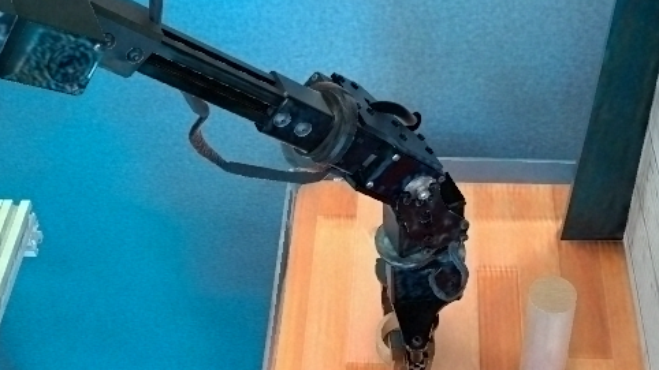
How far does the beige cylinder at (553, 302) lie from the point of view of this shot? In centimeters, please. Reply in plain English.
Around 67.5 cm.
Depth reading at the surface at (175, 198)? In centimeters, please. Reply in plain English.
101.0 cm.
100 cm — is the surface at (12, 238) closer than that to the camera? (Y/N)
Y.
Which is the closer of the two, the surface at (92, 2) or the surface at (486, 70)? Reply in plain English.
The surface at (92, 2).
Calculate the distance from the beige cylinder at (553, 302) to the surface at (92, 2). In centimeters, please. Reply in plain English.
34.8 cm
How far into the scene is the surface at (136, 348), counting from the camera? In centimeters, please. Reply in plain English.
Its depth is about 126.1 cm.
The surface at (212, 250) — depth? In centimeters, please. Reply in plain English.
That's 107.7 cm.
